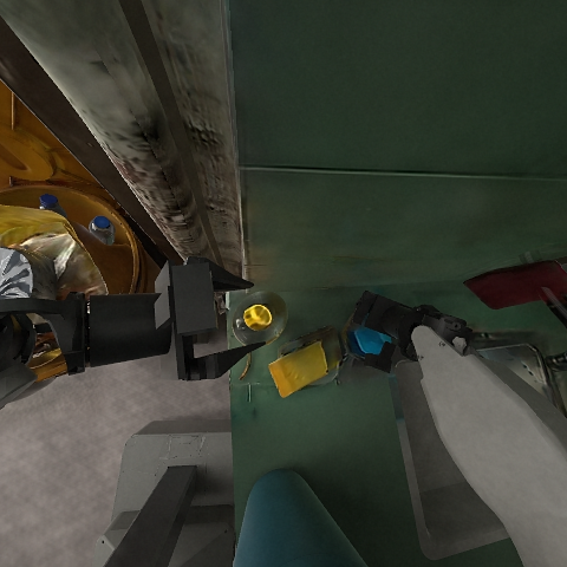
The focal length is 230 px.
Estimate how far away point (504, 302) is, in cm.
40.7
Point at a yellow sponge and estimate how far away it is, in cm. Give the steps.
Pixel: (295, 369)
Opposite edges: (274, 382), (324, 355)
Size in the image = √((324 − 274)² + (382 − 355)²) = 57 px
True size ≈ 11.7 cm
Distance from the camera = focal length × true size / size in the image = 230 × 11.7 / 57 = 47.2 cm
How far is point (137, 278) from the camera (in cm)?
51.2
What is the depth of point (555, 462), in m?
0.183
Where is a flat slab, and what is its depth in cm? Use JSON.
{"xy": [333, 369], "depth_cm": 51.0}
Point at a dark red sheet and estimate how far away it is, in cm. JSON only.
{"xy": [527, 281], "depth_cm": 35.9}
